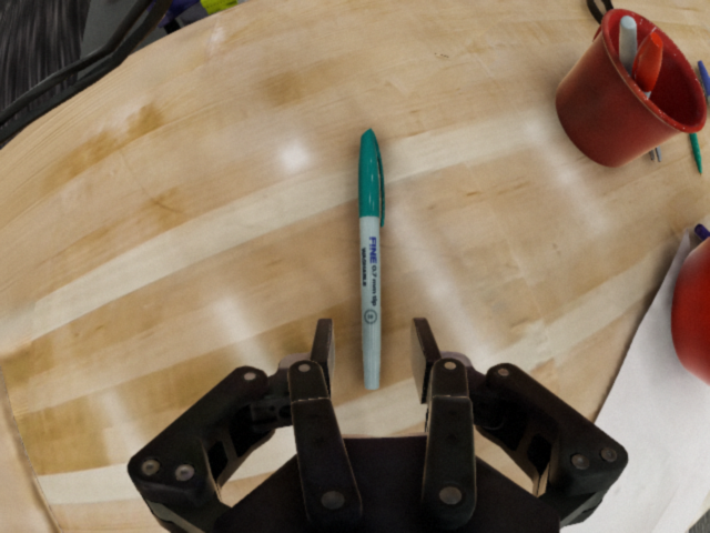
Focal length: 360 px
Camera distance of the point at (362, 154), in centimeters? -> It's about 19.1 cm away.
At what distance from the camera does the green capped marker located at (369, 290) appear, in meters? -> Roughly 0.183 m.
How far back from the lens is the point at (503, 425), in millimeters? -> That's 114 mm.
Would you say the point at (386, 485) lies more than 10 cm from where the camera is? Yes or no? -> No.
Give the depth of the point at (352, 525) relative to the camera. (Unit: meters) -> The depth is 0.060 m.
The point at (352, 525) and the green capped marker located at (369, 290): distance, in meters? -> Roughly 0.130 m.
